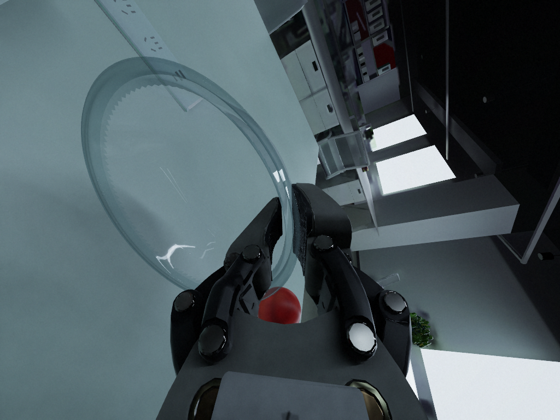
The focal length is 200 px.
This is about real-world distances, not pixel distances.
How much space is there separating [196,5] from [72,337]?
54.2 cm

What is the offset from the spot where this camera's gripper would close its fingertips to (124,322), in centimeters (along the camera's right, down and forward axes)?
(-14.8, 11.2, 5.0)

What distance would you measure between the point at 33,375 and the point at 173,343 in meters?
0.162

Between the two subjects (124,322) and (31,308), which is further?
(124,322)

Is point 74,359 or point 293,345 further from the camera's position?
point 74,359

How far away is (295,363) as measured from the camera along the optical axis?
0.189ft

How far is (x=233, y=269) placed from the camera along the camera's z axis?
0.077 meters

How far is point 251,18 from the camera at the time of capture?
59.7cm

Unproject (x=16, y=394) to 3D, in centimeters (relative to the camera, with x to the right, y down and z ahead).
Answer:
(-17.0, 11.9, 12.8)

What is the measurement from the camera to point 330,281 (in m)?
0.072

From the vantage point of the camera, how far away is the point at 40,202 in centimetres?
15.4

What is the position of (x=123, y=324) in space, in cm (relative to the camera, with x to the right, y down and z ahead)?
(-14.4, 10.6, 18.2)

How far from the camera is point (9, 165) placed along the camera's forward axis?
14.5 cm

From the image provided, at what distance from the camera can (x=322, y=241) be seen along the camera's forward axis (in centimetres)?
7.9

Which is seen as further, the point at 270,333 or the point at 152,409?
the point at 152,409

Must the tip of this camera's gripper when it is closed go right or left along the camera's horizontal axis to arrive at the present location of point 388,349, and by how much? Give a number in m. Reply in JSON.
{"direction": "right", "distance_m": 0.031}

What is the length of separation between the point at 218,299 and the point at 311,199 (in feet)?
0.177

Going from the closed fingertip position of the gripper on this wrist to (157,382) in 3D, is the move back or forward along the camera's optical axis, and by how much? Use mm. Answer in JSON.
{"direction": "forward", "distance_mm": 62}

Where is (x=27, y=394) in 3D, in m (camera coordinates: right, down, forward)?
(-0.168, 0.122, 0.131)

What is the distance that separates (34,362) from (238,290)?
185mm

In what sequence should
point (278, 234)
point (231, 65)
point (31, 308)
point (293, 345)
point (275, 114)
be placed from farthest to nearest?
1. point (275, 114)
2. point (231, 65)
3. point (31, 308)
4. point (278, 234)
5. point (293, 345)

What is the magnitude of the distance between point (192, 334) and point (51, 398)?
172 millimetres

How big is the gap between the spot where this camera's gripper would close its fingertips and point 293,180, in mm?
486

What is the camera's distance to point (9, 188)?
0.143 m

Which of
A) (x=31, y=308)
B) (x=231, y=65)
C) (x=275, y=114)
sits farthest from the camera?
(x=275, y=114)

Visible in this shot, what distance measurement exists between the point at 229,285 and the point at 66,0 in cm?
33.5

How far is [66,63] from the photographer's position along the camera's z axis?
0.615ft
